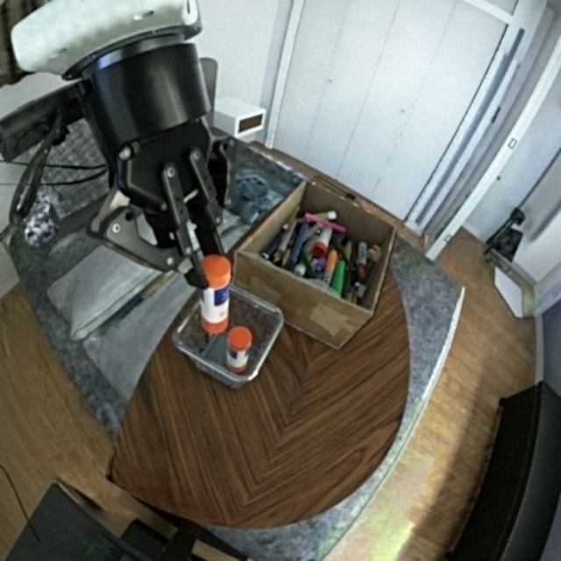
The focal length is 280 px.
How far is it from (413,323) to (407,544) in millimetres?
1266

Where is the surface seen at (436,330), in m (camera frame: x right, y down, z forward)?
(0.717, 0.232, 1.126)

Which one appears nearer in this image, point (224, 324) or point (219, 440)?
point (224, 324)

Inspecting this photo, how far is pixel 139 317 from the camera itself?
0.771 meters

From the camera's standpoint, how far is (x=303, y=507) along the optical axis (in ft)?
0.905

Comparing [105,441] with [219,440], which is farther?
[105,441]

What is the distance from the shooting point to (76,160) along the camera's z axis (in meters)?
0.904

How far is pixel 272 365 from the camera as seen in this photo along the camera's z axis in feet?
1.282

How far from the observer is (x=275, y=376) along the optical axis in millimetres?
381

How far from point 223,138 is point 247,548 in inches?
38.78

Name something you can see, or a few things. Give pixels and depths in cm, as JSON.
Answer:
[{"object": "grey pillow", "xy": [86, 301], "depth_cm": 69.2}, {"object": "glue stick", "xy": [210, 263], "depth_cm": 22.0}, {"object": "pen", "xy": [298, 243], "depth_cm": 45.4}]

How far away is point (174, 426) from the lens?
0.312m

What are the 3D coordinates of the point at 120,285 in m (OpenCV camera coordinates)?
(-0.477, 0.014, 0.733)

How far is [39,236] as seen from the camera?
96.8cm

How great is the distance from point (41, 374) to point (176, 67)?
1746 millimetres

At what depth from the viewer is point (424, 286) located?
1272 mm

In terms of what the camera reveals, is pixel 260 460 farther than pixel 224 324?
Yes

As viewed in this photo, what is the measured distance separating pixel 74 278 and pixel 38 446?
101.7cm
